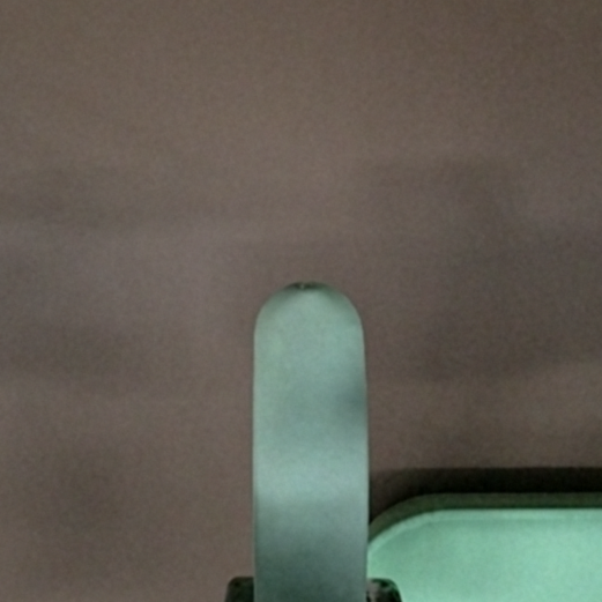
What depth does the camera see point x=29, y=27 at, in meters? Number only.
0.118

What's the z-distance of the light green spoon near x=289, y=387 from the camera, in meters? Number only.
0.064

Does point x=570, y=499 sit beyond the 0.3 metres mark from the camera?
No

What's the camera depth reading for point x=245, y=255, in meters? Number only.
0.142

